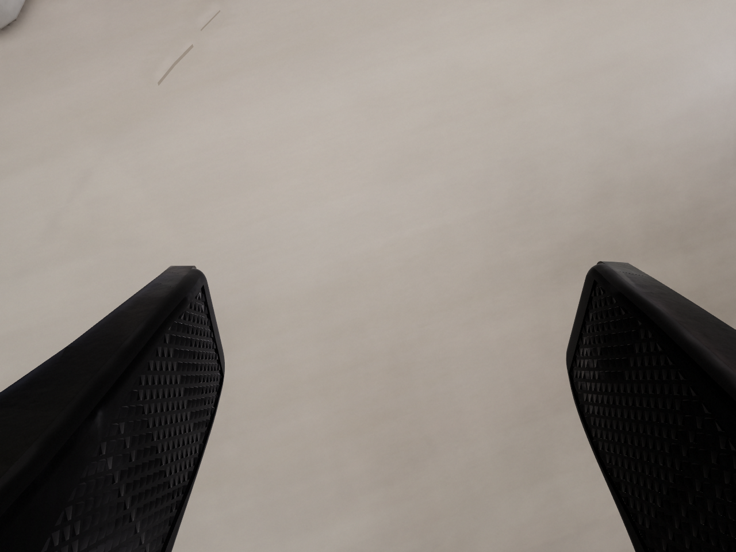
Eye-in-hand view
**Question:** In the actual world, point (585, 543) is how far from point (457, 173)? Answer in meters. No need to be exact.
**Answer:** 0.16 metres

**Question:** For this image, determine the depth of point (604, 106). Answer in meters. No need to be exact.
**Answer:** 0.23 metres

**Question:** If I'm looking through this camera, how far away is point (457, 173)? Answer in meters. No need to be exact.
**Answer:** 0.23 metres

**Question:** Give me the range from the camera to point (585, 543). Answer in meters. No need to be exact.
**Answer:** 0.21 metres

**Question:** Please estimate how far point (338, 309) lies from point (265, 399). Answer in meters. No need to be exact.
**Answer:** 0.05 metres

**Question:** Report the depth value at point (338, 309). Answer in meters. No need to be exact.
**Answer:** 0.22 metres

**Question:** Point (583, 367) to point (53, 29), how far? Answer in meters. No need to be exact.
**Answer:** 0.26 metres

